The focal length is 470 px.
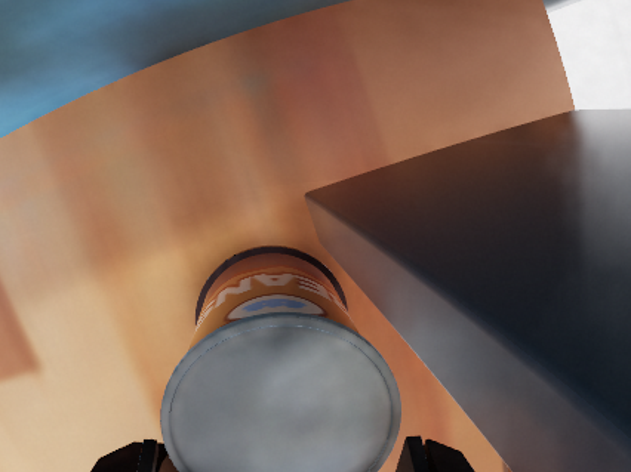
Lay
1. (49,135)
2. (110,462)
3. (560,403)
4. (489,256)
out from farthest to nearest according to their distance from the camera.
(49,135) → (110,462) → (489,256) → (560,403)

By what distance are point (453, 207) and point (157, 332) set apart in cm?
9.9

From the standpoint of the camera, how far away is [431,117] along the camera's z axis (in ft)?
0.43

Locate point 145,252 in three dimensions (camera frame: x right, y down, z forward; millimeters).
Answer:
(-48, 4, 128)

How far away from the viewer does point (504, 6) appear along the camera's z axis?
127 mm

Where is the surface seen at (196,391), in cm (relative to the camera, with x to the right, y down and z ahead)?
(-2.1, 2.7, 7.7)

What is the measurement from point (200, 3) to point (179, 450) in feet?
0.29

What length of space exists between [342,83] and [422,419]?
0.11 meters

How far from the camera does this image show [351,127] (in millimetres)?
129

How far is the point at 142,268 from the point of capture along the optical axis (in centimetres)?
12.8

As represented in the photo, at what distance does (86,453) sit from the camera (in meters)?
0.14

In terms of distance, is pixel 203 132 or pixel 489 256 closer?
pixel 489 256

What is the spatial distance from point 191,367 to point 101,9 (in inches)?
2.52

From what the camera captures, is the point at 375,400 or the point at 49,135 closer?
the point at 375,400

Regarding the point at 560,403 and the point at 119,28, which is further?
the point at 119,28

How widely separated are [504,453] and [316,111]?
0.11 metres

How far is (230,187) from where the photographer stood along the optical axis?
127 millimetres

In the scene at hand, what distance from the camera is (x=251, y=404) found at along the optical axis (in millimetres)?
79

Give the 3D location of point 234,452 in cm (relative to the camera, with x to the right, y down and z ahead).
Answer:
(-1.5, 4.1, 8.0)

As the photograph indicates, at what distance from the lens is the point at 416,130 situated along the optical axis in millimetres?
131

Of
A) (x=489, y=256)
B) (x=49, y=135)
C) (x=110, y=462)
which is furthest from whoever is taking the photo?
(x=49, y=135)

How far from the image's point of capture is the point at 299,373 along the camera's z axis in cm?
7.9
